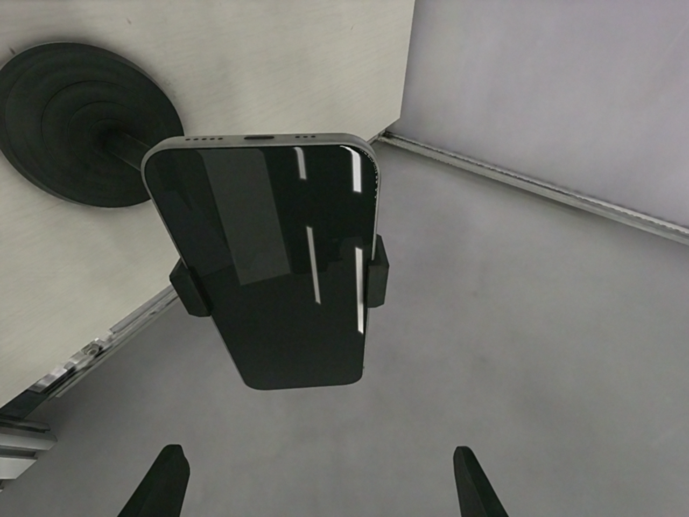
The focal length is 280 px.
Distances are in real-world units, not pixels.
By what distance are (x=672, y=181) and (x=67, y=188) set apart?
75.7 cm

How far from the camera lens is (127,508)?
0.073 meters

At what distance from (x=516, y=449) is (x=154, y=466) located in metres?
0.340

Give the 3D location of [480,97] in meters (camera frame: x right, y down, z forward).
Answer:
(0.255, -0.302, 0.520)

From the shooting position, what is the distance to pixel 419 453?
288mm

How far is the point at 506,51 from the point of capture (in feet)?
1.502

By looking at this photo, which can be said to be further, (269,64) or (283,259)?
(269,64)

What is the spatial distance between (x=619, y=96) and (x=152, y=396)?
758 millimetres

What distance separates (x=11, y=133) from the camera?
166 mm

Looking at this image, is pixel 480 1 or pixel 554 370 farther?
pixel 480 1

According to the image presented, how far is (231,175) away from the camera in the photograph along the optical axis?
8.2 centimetres

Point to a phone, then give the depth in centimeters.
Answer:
[304,247], 10.1 centimeters

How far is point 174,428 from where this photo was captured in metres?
0.307

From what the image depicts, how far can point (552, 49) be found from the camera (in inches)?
16.71

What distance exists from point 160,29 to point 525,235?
53.6 centimetres

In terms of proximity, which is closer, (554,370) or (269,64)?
(269,64)

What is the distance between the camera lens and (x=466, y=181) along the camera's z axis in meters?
0.571

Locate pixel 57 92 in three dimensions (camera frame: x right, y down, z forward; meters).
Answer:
(-0.179, -0.103, 0.174)
